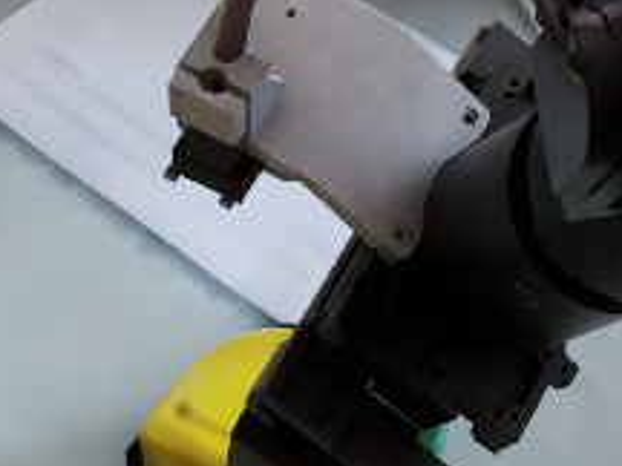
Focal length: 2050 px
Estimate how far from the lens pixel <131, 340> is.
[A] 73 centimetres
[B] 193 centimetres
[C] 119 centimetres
[A] 73 centimetres
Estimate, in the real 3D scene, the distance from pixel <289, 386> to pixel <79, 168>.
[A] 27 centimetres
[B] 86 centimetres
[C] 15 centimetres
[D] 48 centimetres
[A] 27 centimetres
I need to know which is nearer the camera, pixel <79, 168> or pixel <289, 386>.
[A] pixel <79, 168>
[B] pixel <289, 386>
[B] pixel <289, 386>
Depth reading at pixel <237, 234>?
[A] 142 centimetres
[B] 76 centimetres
[B] 76 centimetres
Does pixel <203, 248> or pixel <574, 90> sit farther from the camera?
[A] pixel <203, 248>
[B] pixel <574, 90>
[A] pixel <203, 248>
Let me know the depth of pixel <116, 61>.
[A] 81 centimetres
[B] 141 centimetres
[A] 81 centimetres
